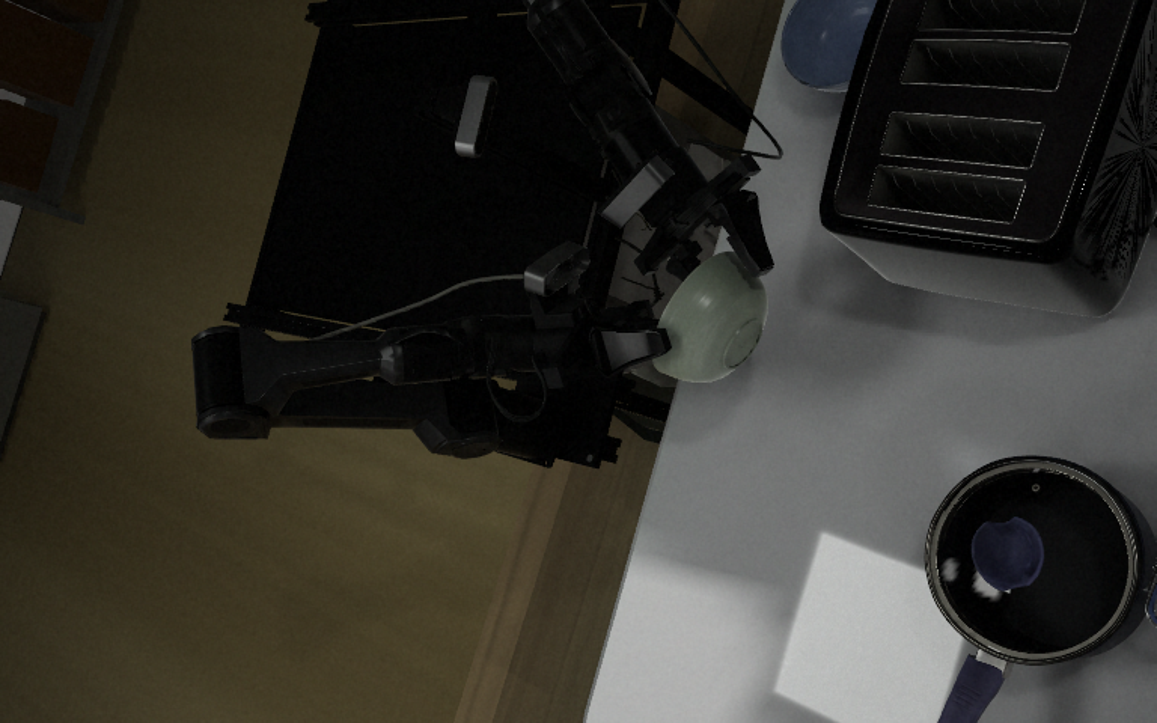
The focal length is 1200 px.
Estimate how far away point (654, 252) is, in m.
1.12
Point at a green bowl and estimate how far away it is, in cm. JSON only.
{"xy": [722, 330], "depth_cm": 105.8}
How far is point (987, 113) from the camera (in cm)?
97.2
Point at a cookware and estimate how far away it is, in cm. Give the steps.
Location: (1035, 586)
Edges: (929, 587), (1135, 535)
Size in pixels = √((1135 - 929)² + (587 - 535)²) = 212 px
Actual size ≈ 16.6 cm
Distance = focal length × actual size / size in pixels = 1200 × 16.6 / 212 = 94.0 cm
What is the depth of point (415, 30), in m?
1.84
